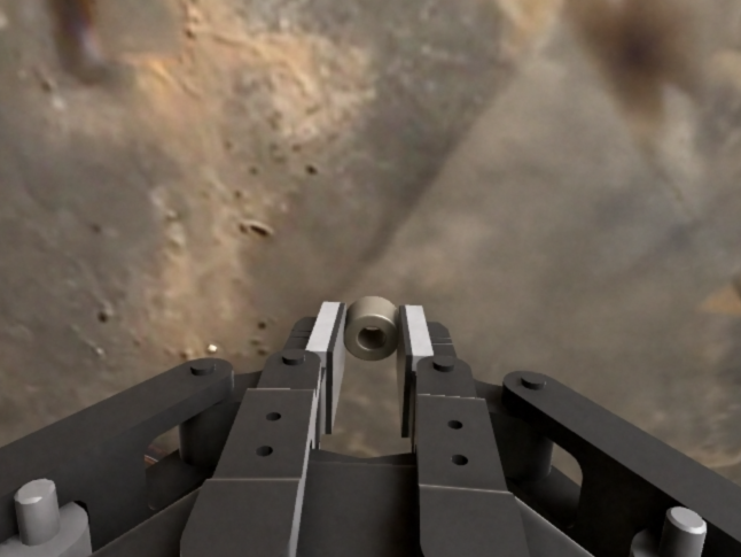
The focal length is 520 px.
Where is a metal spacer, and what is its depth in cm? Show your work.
Pixel: (383, 342)
Endpoints: (371, 296), (371, 360)
Size in pixels = 360 - 296 = 64 px
Physical size ≈ 1.9 cm
Depth = focal length · physical size / size in pixels = 520 · 1.9 / 64 = 15.4 cm
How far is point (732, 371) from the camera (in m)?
0.209
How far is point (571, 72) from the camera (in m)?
0.160
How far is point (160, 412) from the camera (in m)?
0.094
